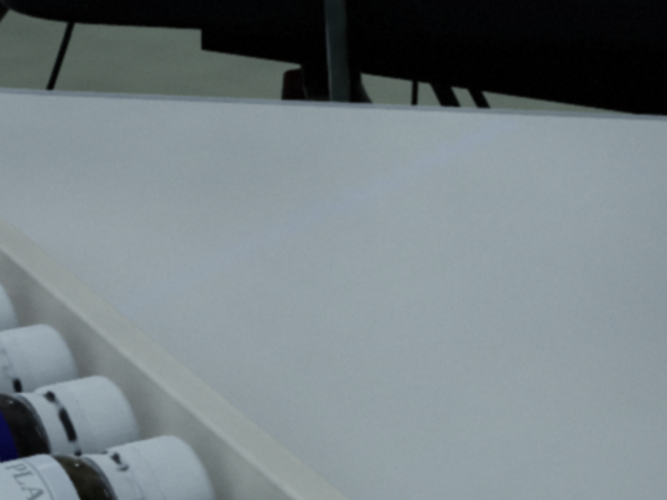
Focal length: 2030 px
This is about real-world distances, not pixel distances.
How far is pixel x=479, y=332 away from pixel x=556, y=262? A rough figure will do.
4 centimeters
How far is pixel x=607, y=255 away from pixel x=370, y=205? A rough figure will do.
6 centimeters
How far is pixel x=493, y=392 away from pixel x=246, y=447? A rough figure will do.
10 centimeters
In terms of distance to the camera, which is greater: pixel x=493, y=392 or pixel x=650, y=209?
pixel x=650, y=209
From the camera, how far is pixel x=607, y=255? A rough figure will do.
42 centimeters
